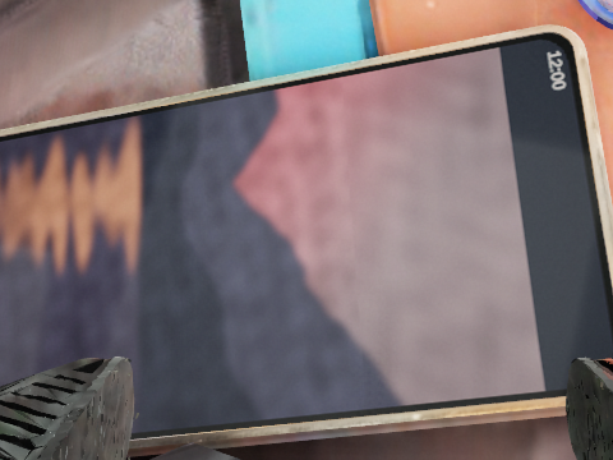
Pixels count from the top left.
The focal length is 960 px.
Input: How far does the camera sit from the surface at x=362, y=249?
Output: Roughly 19.5 cm.
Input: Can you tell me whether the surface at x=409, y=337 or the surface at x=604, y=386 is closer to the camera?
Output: It's the surface at x=604, y=386.
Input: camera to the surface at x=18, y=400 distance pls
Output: Depth: 10.7 cm.
